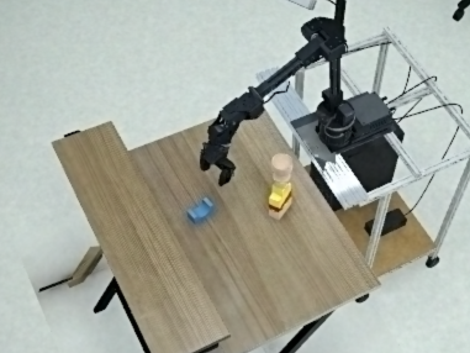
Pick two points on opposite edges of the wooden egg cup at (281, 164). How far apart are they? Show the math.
Physical size ≈ 7.1 cm
Edges: (281, 153), (281, 183)
Size in pixels = 183 - 153 = 30 px
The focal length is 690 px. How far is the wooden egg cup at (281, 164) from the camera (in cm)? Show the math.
Depth = focal length * physical size / size in pixels = 690 * 7.1 / 30 = 163.3 cm
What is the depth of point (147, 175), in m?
1.77
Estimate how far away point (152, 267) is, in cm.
149.4
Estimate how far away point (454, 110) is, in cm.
195.6
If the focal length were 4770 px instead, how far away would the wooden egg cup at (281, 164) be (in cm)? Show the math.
Depth = focal length * physical size / size in pixels = 4770 * 7.1 / 30 = 1128.9 cm
